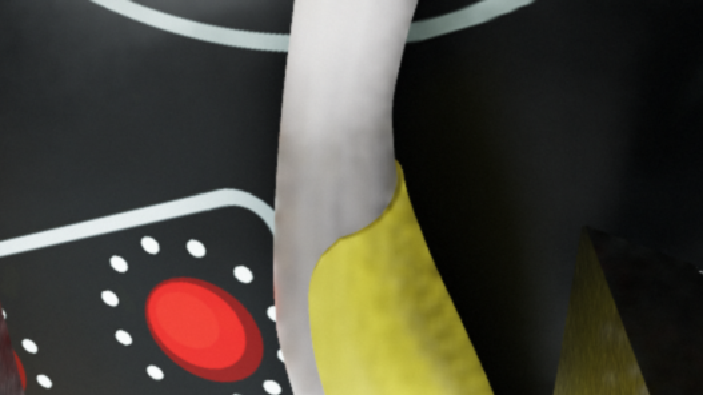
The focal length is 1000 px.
For this frame, decide whether the end effector is aligned with the spot at pixel (679, 239) to within 0.02 m. Answer yes or no.
Answer: no
how far forward must the claw go to be level with the spot at pixel (63, 283)
Give it in meters. Digits only.
Answer: 0.035
In this image, is the spot at pixel (587, 46) less than 0.05 m from the tips of the fingers? Answer yes or no.
Answer: yes
The gripper needs to line up with the spot at pixel (63, 283); what side-to-side move does that take, in meters? Digits only. Use signs: + is right.
Answer: -0.030
how far do I still have to push forward to be even with the spot at pixel (679, 239)
Give it in meters. Digits only.
Answer: 0.011
